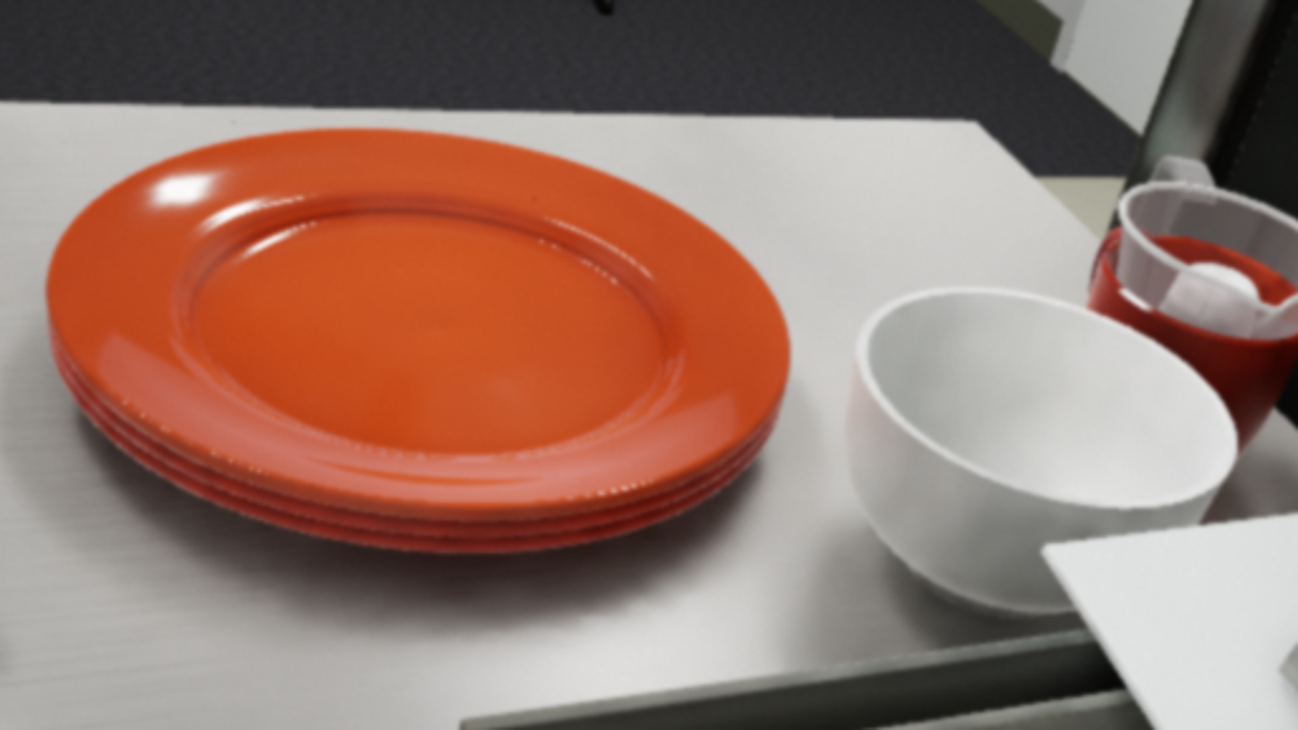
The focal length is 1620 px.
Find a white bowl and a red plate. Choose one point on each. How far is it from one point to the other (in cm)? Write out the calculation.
White bowl: at (943, 428), depth: about 59.7 cm
Red plate: at (327, 344), depth: about 57.0 cm
Gap across the image: about 22.1 cm
Depth gap = 59.7 - 57.0 = 2.7 cm
Distance = sqrt(gap across the image^2 + depth gap^2) = sqrt(22.1^2 + 2.7^2) = 22.3 cm
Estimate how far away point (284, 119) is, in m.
0.737
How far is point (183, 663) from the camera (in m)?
0.460
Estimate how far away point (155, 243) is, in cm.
57.7
